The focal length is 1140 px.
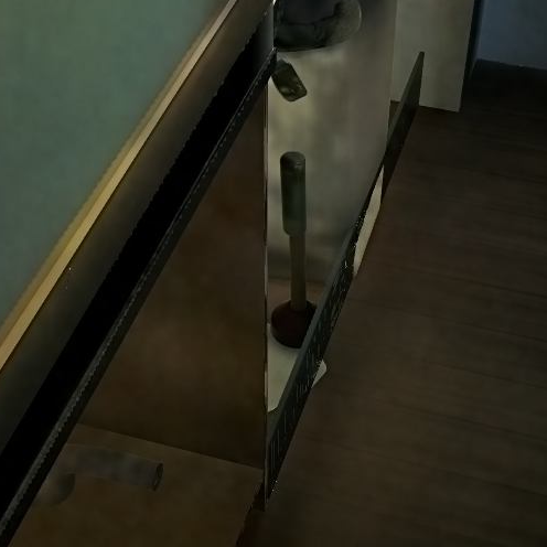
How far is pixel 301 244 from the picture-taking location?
6.872 feet

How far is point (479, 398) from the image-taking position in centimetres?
215.3

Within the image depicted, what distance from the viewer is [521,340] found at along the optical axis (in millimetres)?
2265

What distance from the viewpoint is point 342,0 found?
6.327 feet

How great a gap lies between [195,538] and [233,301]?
16.05 inches

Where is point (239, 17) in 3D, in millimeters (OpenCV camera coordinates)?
(-36, -271, 1213)

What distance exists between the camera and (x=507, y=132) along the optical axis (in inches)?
109.15

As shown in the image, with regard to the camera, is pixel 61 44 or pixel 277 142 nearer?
pixel 61 44

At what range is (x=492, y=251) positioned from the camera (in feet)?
8.06

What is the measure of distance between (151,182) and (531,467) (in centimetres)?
121.7

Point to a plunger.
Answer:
(291, 312)

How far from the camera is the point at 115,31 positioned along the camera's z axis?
0.91 metres

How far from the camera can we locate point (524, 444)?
2073 mm

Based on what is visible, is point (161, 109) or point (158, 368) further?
point (158, 368)

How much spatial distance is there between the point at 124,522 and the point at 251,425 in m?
0.25

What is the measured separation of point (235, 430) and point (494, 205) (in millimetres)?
1007

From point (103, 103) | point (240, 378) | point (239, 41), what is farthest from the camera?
point (240, 378)

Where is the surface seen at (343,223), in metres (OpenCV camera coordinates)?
(0.138, -0.099, 2.253)
